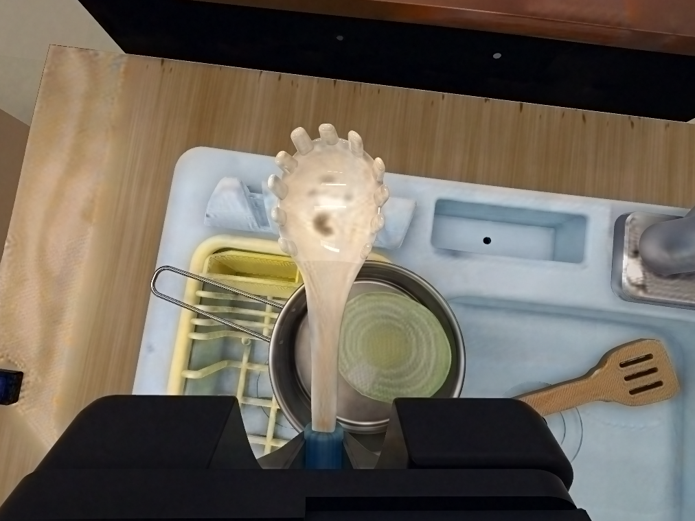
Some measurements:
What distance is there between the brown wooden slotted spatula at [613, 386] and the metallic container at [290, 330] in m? I get 0.236 m.
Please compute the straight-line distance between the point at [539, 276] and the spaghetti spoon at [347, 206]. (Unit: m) Roughly 0.155 m.
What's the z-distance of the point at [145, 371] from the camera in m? Estimated at 0.223 m.
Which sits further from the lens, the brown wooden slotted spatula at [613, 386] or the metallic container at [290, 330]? The brown wooden slotted spatula is the farther one.
